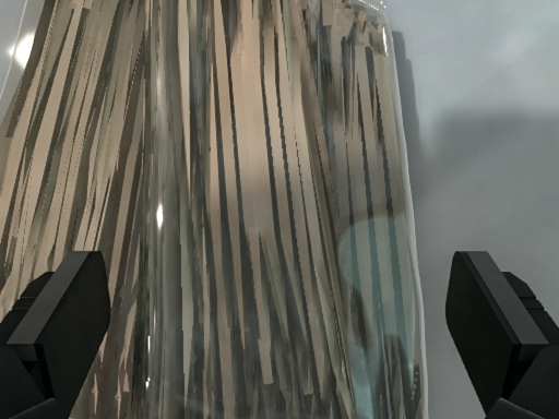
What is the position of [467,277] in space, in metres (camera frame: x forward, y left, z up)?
(0.126, -0.042, -0.015)

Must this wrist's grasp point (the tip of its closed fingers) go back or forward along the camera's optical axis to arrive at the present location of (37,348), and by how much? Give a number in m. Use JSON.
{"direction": "back", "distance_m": 0.043}

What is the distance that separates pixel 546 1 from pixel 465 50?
0.027 meters

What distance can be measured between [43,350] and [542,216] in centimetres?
15.7

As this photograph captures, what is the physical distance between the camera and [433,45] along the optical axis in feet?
0.568

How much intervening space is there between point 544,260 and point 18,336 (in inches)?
6.41

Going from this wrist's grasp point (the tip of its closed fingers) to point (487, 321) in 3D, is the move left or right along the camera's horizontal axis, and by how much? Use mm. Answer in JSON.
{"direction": "right", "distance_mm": 43}

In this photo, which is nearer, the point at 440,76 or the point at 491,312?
the point at 491,312

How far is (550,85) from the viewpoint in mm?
176

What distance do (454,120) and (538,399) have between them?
4.28 inches

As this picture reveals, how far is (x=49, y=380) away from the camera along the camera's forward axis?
4.15 inches

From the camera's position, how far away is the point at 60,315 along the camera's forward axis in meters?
0.110

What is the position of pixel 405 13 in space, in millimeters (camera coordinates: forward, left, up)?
(171, -38, 60)

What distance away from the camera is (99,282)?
0.134 m

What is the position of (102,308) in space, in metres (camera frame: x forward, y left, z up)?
(0.136, 0.043, -0.024)

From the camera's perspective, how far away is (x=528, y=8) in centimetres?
17.0

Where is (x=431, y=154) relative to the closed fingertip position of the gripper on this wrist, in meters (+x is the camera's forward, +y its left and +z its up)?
(0.036, -0.050, 0.033)

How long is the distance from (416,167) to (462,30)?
44 mm

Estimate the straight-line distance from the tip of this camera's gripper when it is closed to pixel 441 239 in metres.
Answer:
0.070

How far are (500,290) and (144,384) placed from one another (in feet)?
0.280

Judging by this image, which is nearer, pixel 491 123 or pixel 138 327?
pixel 138 327

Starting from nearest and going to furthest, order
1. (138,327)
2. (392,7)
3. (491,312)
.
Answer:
(491,312)
(138,327)
(392,7)

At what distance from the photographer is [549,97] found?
0.580 feet

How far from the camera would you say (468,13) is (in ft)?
0.560

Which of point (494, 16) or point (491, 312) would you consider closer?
point (491, 312)

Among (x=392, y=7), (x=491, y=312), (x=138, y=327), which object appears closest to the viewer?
(x=491, y=312)

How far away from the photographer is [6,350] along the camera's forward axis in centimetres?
9.8
